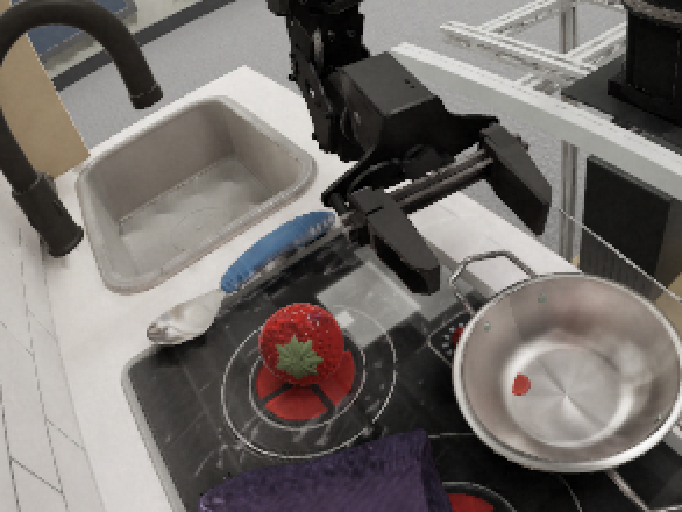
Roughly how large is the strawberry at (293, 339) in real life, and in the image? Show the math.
Physical size ≈ 3.8 cm
Endpoints: (265, 325), (339, 362)
Size in the image = sqrt((339 - 265)^2 + (362 - 325)^2) = 83 px
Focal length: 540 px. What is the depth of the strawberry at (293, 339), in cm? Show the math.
Distance = focal length * physical size / size in the image = 540 * 3.8 / 83 = 24.7 cm
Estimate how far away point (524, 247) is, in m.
0.29
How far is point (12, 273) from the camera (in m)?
0.31
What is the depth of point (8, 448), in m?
0.18
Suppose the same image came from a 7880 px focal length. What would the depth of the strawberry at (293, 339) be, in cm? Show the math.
Distance = focal length * physical size / size in the image = 7880 * 3.8 / 83 = 360.8 cm
